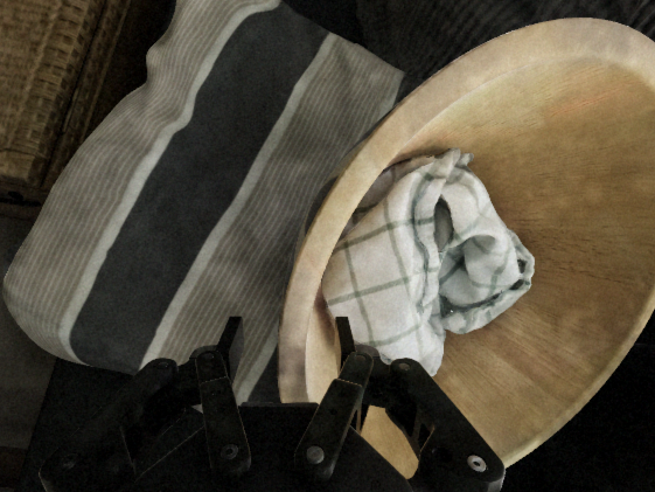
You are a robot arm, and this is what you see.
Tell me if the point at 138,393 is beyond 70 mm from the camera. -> Yep.
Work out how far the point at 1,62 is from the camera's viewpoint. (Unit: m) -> 0.479
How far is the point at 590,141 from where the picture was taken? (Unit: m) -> 0.244
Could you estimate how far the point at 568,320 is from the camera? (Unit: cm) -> 30.5
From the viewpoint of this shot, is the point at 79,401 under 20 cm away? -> Nope.
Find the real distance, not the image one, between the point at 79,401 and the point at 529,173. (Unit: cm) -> 52.2
